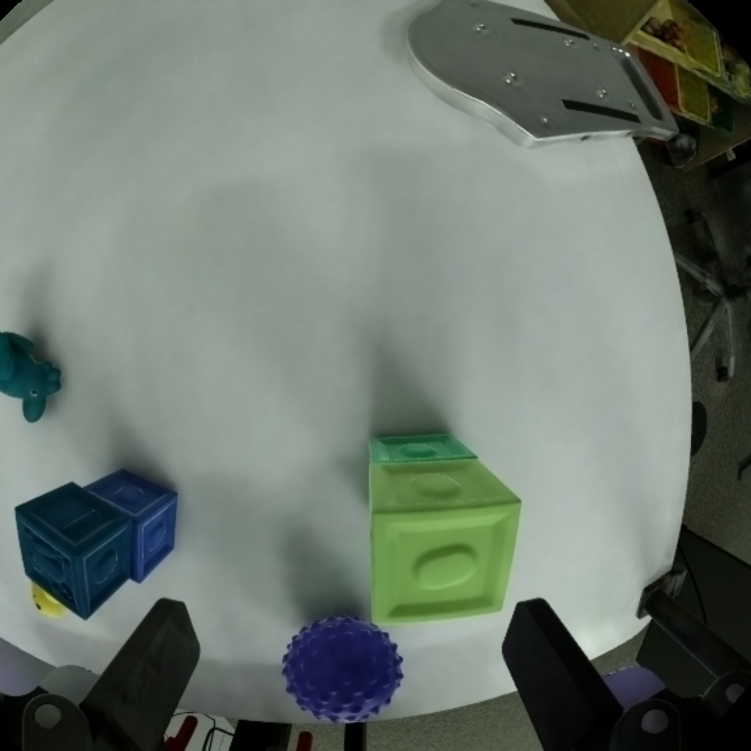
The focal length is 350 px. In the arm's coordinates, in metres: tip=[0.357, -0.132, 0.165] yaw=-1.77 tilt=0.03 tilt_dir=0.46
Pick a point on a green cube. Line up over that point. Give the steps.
Green cube: at (397, 450)
Going straight down, the gripper lands at: (357, 458)
Offset right in the image ≈ 0.022 m
Offset up in the image ≈ 0.012 m
Image right, in the arm's axes = (cos(yaw), sin(yaw)) = (cos(-1.77), sin(-1.77)) = (-0.198, -0.980)
Image up, in the arm's axes = (-sin(yaw), cos(yaw)) = (0.980, -0.198)
Move = offset right × image right + offset up × image up = 0.022 × (-0.198, -0.980) + 0.012 × (0.980, -0.198) = (0.007, -0.024) m
Target = tip + move = (0.357, -0.132) + (0.007, -0.024) = (0.364, -0.156) m
Length of the move = √(0.007² + (-0.024)²) = 0.025 m
Lined up to begin with (within 0.02 m)? 0.025 ≥ 0.02, so no
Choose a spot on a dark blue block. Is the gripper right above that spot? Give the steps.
Dark blue block: at (68, 559)
Going straight down, the gripper lands at: (357, 458)
Offset right in the image ≈ -0.145 m
Offset up in the image ≈ -0.035 m
Image right, in the arm's axes = (cos(yaw), sin(yaw)) = (cos(-1.77), sin(-1.77)) = (-0.198, -0.980)
Image up, in the arm's axes = (-sin(yaw), cos(yaw)) = (0.980, -0.198)
Move = offset right × image right + offset up × image up = -0.145 × (-0.198, -0.980) + (-0.035) × (0.980, -0.198) = (-0.006, 0.149) m
Target = tip + move = (0.357, -0.132) + (-0.006, 0.149) = (0.351, 0.017) m
Length of the move = √((-0.006)² + 0.149²) = 0.149 m
Lined up (within 0.02 m)? 0.149 ≥ 0.02, so no
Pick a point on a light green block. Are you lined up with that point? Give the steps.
Light green block: at (428, 552)
Going straight down, the gripper lands at: (357, 458)
Offset right in the image ≈ 0.026 m
Offset up in the image ≈ -0.004 m
Image right, in the arm's axes = (cos(yaw), sin(yaw)) = (cos(-1.77), sin(-1.77)) = (-0.198, -0.980)
Image up, in the arm's axes = (-sin(yaw), cos(yaw)) = (0.980, -0.198)
Move = offset right × image right + offset up × image up = 0.026 × (-0.198, -0.980) + (-0.004) × (0.980, -0.198) = (-0.009, -0.025) m
Target = tip + move = (0.357, -0.132) + (-0.009, -0.025) = (0.348, -0.157) m
Length of the move = √((-0.009)² + (-0.025)²) = 0.027 m
Lined up (within 0.02 m)? 0.027 ≥ 0.02, so no
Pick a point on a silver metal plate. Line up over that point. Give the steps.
Silver metal plate: at (546, 93)
Going straight down, the gripper lands at: (357, 458)
Offset right in the image ≈ 0.148 m
Offset up in the image ≈ 0.275 m
Image right, in the arm's axes = (cos(yaw), sin(yaw)) = (cos(-1.77), sin(-1.77)) = (-0.198, -0.980)
Image up, in the arm's axes = (-sin(yaw), cos(yaw)) = (0.980, -0.198)
Move = offset right × image right + offset up × image up = 0.148 × (-0.198, -0.980) + 0.275 × (0.980, -0.198) = (0.240, -0.199) m
Target = tip + move = (0.357, -0.132) + (0.240, -0.199) = (0.597, -0.331) m
Length of the move = √(0.240² + (-0.199)²) = 0.312 m
Lined up to begin with (within 0.02 m)? 0.312 ≥ 0.02, so no
